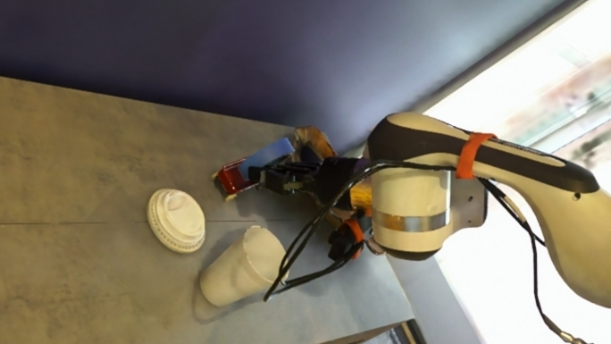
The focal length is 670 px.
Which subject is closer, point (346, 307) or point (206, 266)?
point (206, 266)

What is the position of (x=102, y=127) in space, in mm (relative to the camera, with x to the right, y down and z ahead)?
(-300, -66, 965)

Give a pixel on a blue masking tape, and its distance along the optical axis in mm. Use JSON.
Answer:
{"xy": [281, 149], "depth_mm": 1043}

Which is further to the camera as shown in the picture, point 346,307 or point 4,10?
point 346,307

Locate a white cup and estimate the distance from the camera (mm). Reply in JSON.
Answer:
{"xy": [253, 257], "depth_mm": 972}

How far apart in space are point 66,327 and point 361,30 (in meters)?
0.760

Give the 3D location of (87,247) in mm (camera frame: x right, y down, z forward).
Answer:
(-276, 96, 830)

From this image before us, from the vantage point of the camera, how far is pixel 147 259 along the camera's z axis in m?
0.898

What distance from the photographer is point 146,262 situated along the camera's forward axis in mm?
894

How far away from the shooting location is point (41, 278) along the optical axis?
75.7 cm

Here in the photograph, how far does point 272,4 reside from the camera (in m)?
1.032

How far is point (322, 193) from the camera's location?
0.958m

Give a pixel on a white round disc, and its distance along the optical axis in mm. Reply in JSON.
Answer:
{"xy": [158, 231], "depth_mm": 928}

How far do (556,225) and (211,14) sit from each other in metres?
0.567

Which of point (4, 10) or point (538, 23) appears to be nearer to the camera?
point (4, 10)

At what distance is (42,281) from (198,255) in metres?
0.267

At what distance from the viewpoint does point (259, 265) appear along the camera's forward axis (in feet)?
3.183

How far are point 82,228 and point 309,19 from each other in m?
0.525

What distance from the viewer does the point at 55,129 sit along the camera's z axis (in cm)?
89.3

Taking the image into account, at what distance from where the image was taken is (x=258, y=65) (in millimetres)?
1192
